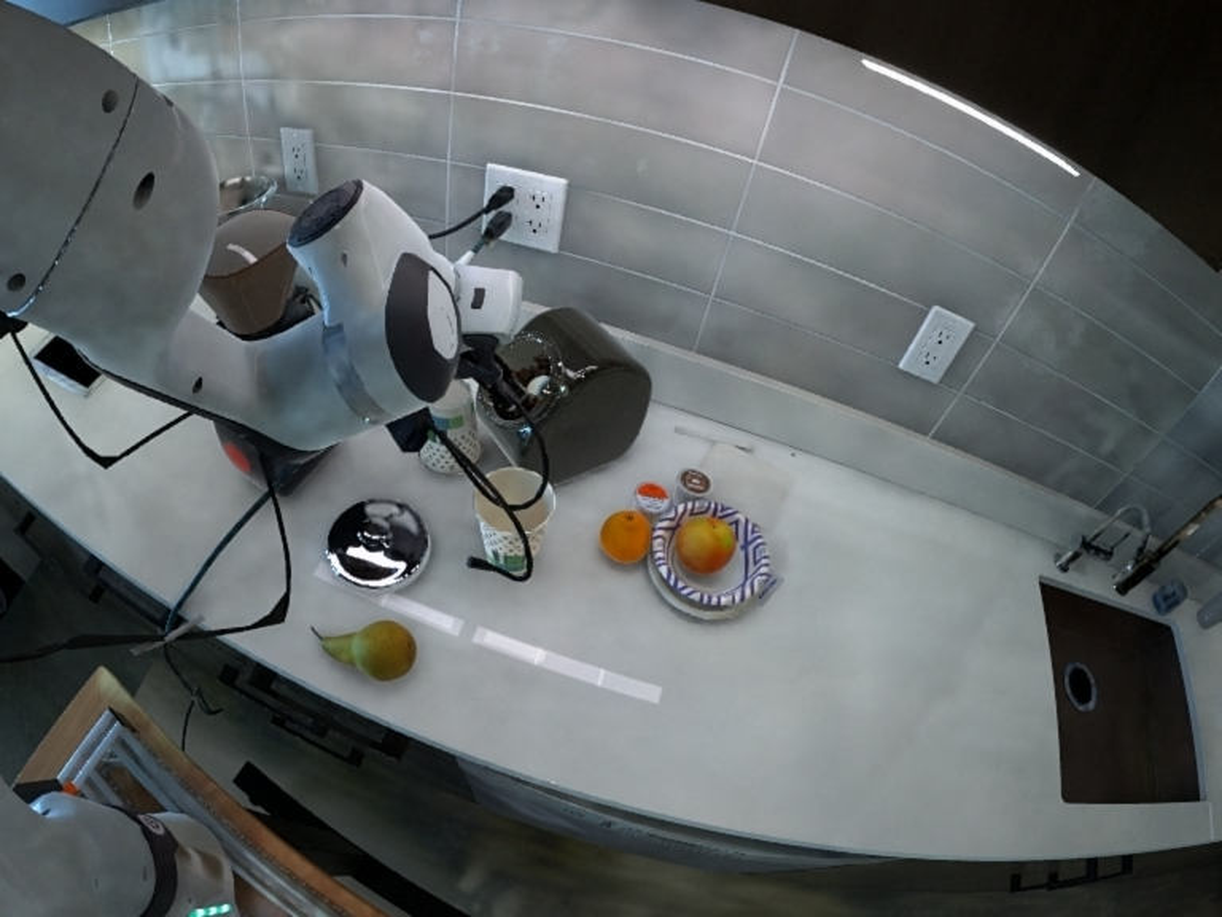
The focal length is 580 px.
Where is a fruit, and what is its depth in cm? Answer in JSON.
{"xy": [692, 546], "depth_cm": 68.1}
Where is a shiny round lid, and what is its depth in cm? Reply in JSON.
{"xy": [385, 540], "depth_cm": 64.6}
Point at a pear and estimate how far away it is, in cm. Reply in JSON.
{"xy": [389, 659], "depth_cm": 52.4}
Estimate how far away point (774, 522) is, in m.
0.793
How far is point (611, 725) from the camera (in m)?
0.576
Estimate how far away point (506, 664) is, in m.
0.601
